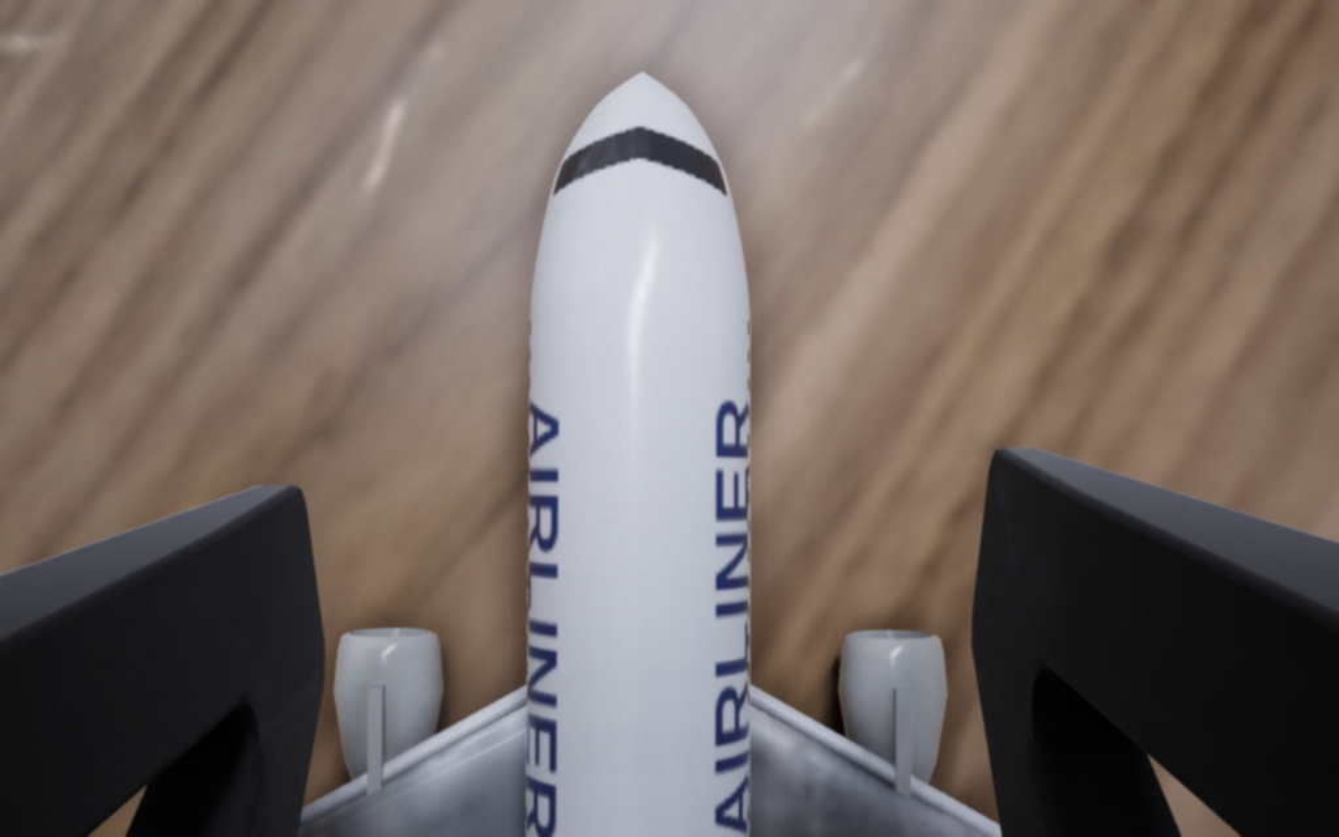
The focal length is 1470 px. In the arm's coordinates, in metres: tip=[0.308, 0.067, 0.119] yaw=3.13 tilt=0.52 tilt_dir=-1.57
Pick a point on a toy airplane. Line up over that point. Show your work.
Toy airplane: pixel (613, 444)
Going straight down, the gripper lands at: (650, 546)
Offset right in the picture ≈ -0.003 m
Offset up in the picture ≈ 0.008 m
Picture right, in the arm's axes = (cos(yaw), sin(yaw)) = (cos(3.13), sin(3.13)) = (-1.000, 0.012)
Picture up, in the arm's axes = (-sin(yaw), cos(yaw)) = (-0.012, -1.000)
Move = offset right × picture right + offset up × picture up = -0.003 × (-1.000, 0.012) + 0.008 × (-0.012, -1.000) = (0.003, -0.008) m
New position = tip + move = (0.308, 0.067) + (0.003, -0.008) = (0.311, 0.059) m
Distance to move = √(0.003² + (-0.008)²) = 0.009 m
Lined up before moving (within 0.02 m)? 0.009 < 0.02, so yes
